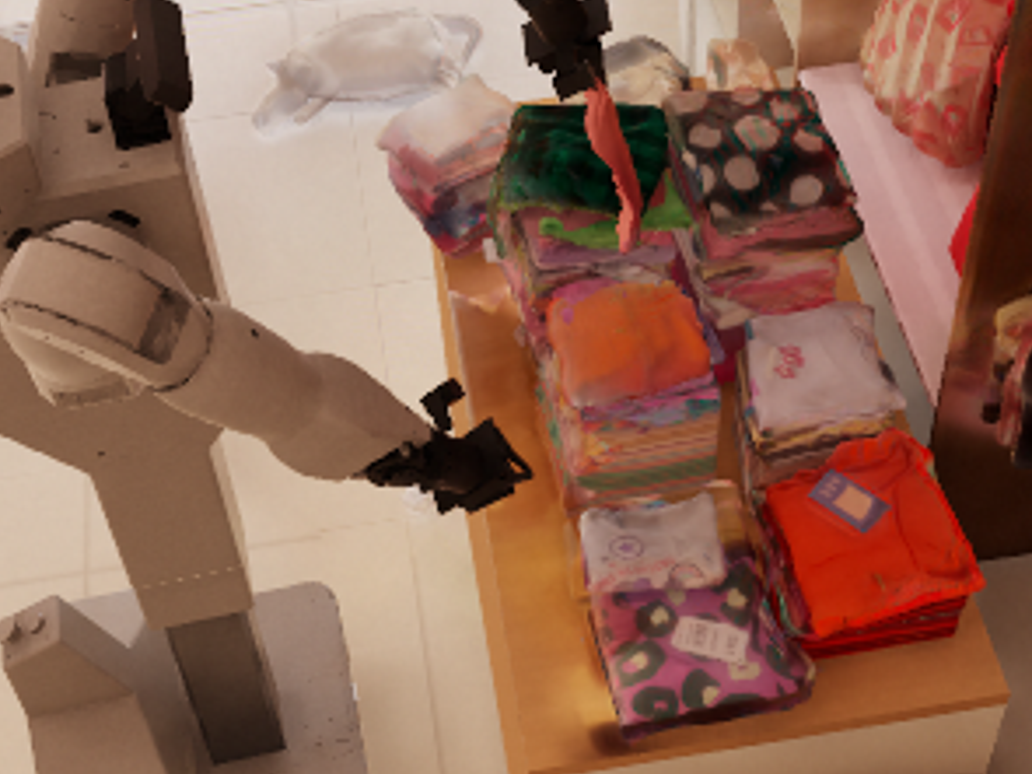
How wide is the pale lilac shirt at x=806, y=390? Approximately 0.5 feet.
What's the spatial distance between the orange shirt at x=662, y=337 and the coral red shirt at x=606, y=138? Approximately 1.0 feet.
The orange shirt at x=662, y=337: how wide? Approximately 0.6 feet.
